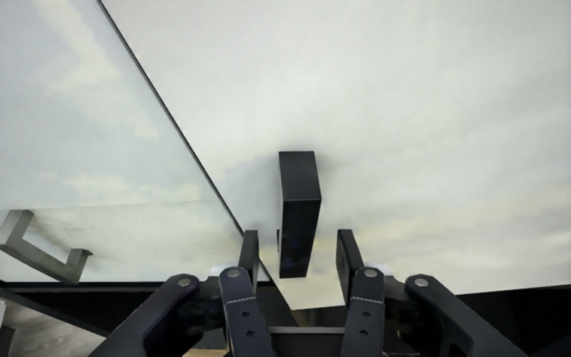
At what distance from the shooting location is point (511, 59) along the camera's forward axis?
13.5 cm

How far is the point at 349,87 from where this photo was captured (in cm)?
14.3

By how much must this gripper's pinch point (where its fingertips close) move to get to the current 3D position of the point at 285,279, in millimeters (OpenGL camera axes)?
(-7, -46, -104)

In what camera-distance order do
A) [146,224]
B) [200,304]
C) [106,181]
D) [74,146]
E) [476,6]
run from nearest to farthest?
[476,6], [200,304], [74,146], [106,181], [146,224]

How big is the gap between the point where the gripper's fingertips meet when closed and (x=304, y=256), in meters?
0.007

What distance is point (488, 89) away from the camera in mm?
146

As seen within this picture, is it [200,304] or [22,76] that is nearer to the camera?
[200,304]

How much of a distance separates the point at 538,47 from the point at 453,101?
3.2 centimetres

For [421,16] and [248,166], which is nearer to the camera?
[421,16]

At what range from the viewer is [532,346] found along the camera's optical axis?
58.9 cm

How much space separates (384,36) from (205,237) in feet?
0.78

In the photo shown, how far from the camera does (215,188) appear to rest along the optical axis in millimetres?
244

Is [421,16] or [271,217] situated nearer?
[421,16]

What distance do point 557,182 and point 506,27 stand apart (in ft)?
0.39

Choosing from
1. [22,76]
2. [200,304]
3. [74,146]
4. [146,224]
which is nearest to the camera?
[200,304]

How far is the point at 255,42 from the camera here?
0.12 meters

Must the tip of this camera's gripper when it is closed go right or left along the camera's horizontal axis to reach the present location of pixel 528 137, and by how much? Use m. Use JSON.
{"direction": "right", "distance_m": 0.104}

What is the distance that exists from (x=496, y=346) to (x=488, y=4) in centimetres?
10.6

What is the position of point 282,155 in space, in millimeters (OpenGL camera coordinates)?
(-2, 10, -171)

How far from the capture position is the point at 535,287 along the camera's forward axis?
35.5 cm

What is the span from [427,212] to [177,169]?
0.507 ft

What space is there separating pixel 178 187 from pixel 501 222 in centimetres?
21.0

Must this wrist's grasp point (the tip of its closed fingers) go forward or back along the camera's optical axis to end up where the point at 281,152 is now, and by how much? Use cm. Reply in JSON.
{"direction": "back", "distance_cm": 2.9}

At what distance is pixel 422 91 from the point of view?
0.477 feet

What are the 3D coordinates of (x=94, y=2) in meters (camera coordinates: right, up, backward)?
(-0.074, 0.068, -0.145)

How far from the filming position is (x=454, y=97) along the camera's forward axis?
0.488 ft

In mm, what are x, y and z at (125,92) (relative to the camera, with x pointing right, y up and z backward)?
(-78, 42, -183)
